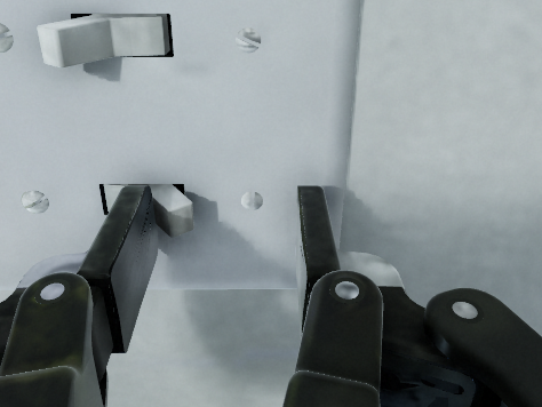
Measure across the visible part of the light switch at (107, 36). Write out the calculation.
Real size ≈ 2.8 cm
Endpoints: (40, 45), (167, 29)
Apparent size = √((167 - 40)² + (45 - 29)²) = 128 px
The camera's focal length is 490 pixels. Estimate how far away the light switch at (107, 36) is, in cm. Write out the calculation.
Distance = focal length × real size / apparent size = 490 × 2.8 / 128 = 10.7 cm
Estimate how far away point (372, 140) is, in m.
0.135
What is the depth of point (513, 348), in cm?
7.3
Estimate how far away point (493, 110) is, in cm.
13.1
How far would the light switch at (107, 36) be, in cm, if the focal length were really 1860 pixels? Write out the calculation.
Distance = focal length × real size / apparent size = 1860 × 2.8 / 128 = 40.7 cm
